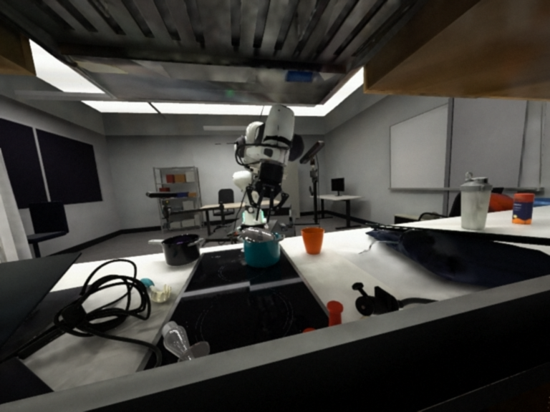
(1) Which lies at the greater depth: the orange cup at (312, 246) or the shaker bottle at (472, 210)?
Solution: The shaker bottle.
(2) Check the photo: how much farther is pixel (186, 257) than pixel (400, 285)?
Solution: Approx. 17.2 centimeters.
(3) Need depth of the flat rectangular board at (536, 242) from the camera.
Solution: Approx. 40.2 centimeters.
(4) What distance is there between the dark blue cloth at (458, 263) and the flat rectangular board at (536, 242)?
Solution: Approx. 20.3 centimeters.
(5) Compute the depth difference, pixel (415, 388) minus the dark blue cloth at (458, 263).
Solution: Approx. -20.8 centimeters.
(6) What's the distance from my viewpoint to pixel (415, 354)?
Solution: Approx. 17.2 centimeters.
